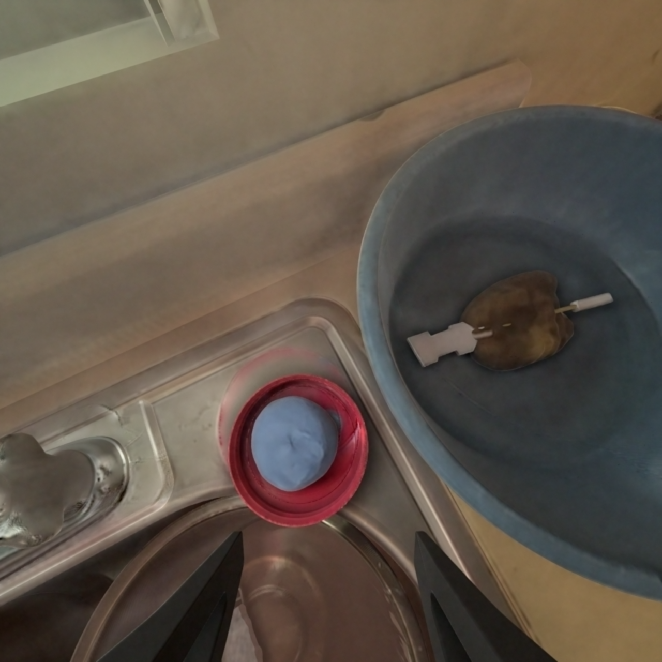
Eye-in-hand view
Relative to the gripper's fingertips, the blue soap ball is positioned 2.8 centimetres to the left, 0.5 centimetres up and 6.6 centimetres forward.
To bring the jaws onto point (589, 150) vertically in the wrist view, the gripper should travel 17.6 centimetres up.
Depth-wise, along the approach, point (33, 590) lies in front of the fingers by 13.3 centimetres.
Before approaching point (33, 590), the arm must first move 29.7 centimetres to the left and 20.9 centimetres down.
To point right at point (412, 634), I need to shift 6.5 centimetres to the right and 17.8 centimetres down.
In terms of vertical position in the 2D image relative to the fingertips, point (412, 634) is further down.
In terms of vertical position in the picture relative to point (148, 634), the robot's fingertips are further up.
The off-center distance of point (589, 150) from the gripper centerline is 16.3 centimetres to the right.
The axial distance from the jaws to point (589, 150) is 10.0 centimetres.
